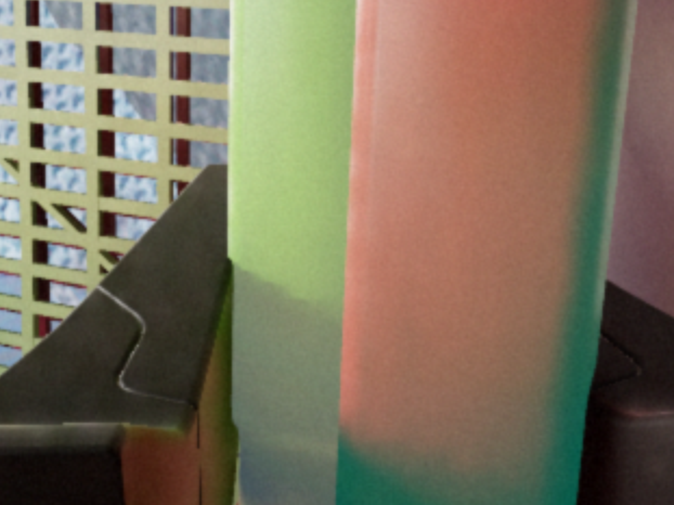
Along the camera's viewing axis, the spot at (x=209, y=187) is 3.9 inches out.
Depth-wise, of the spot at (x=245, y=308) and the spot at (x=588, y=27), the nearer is the spot at (x=588, y=27).
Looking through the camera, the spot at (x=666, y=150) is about 18.9 inches away.
